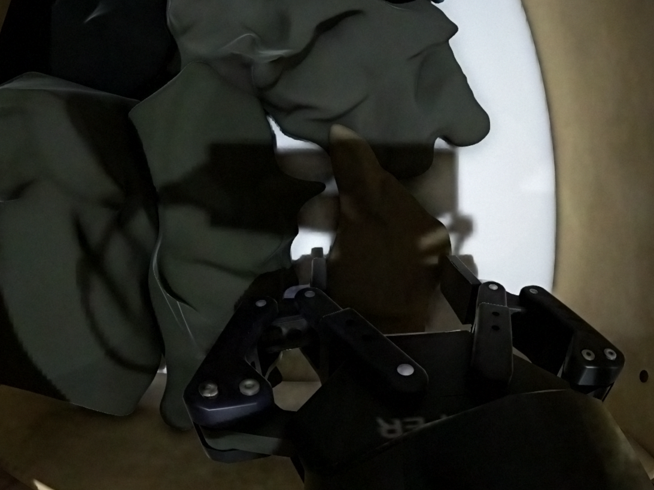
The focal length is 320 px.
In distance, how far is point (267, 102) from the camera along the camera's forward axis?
15.0 cm

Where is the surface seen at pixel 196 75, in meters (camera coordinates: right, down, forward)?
(-0.064, -0.086, 0.135)

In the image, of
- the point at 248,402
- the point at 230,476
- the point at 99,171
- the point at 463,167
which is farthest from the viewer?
the point at 463,167

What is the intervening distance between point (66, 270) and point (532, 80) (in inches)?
11.99

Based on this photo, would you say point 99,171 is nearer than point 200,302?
Yes

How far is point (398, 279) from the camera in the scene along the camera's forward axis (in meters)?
0.17

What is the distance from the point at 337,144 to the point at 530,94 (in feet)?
0.51

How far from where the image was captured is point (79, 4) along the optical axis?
10.9cm

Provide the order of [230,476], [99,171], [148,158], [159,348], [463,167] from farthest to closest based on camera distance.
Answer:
1. [463,167]
2. [159,348]
3. [148,158]
4. [230,476]
5. [99,171]

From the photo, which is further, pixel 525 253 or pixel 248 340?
pixel 525 253

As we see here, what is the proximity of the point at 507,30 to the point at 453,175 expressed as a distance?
0.13 m

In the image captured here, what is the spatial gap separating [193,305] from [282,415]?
0.08 meters

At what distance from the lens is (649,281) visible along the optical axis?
4.05 inches

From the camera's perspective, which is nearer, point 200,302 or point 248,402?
point 248,402

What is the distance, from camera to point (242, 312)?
0.11 m

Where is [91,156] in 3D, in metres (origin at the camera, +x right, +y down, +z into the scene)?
(-0.084, -0.033, 0.090)

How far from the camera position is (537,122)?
183 mm

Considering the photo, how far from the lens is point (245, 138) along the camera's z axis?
0.15m

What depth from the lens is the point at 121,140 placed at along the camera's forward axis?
0.12m

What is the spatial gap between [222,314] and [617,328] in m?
0.22

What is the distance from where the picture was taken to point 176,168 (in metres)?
0.14

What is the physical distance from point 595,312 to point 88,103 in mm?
289

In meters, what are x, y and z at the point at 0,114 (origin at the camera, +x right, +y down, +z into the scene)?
(-0.120, -0.051, 0.066)
